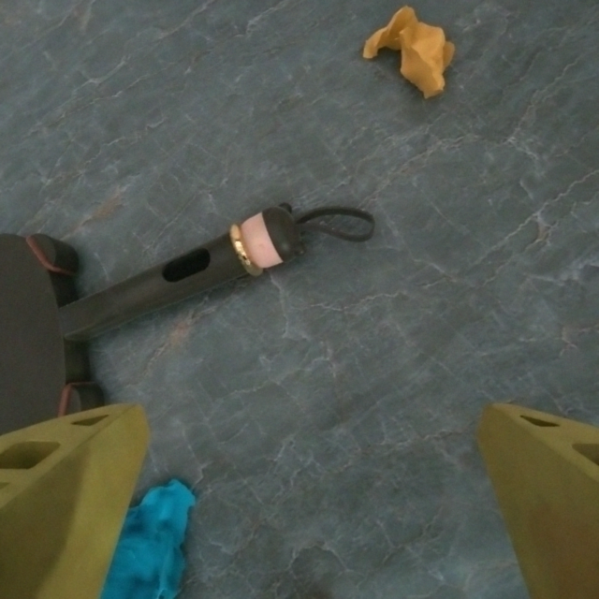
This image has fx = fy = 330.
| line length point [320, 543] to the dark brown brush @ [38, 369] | 16.9 centimeters |
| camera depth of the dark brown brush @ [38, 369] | 17.7 centimeters |
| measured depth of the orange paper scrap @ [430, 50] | 16.6 centimeters |
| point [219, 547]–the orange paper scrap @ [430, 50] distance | 26.7 centimeters |
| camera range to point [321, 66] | 20.3 centimeters |
